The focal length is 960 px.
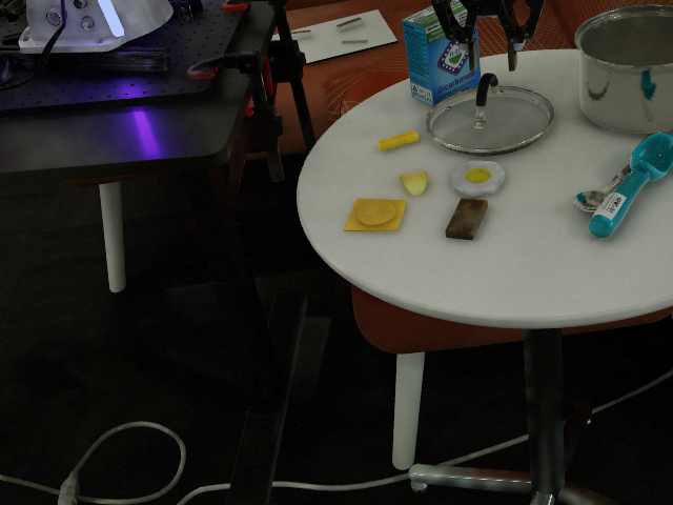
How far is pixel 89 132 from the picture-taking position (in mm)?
1234

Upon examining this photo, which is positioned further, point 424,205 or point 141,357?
point 141,357

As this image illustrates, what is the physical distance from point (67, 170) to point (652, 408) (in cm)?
116.6

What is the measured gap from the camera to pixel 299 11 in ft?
7.923

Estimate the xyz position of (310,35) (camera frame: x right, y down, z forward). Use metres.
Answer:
(-0.060, -0.506, 2.232)

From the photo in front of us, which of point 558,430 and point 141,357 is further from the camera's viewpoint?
point 141,357

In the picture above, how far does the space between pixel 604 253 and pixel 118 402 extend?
129.2cm

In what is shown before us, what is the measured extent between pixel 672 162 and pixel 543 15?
1.111 m

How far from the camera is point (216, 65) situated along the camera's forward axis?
1.267m

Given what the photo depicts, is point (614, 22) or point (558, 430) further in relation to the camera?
point (558, 430)

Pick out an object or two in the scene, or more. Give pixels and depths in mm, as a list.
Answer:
- toy chocolate bar [463, 217]: 1099 mm
- white board [327, 46]: 2185 mm
- metal spoon [595, 197]: 1100 mm
- teal utensil [606, 219]: 1028 mm
- glass pot lid [461, 132]: 1231 mm
- toy fried egg [465, 183]: 1158 mm

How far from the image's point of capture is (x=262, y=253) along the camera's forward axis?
7.805 feet

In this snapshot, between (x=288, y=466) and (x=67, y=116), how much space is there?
32.84 inches

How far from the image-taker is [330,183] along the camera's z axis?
4.005 ft

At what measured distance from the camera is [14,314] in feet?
7.688

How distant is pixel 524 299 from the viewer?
3.233ft

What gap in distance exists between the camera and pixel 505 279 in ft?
3.332

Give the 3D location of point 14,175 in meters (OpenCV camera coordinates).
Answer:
(-0.399, -0.096, 1.186)
